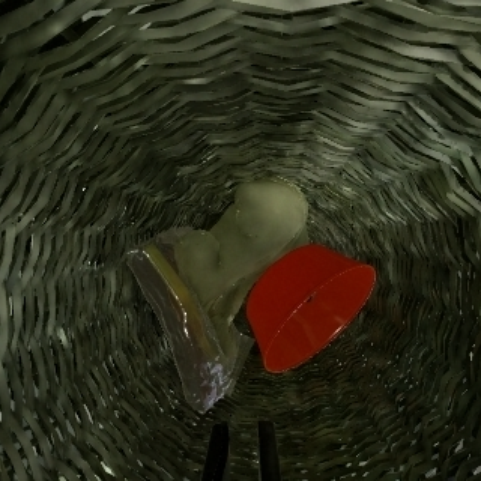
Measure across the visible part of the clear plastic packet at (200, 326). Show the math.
Actual size ≈ 15.2 cm
Endpoints: (158, 231), (231, 394)
Apparent size = √((231 − 158)² + (394 − 231)²) = 179 px
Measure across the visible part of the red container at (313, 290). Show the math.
Actual size ≈ 9.5 cm
Endpoints: (258, 345), (347, 257)
Apparent size = √((347 − 258)² + (345 − 257)²) = 125 px
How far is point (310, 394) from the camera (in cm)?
23.7
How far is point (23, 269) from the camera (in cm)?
13.6
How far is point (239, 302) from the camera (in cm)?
23.7
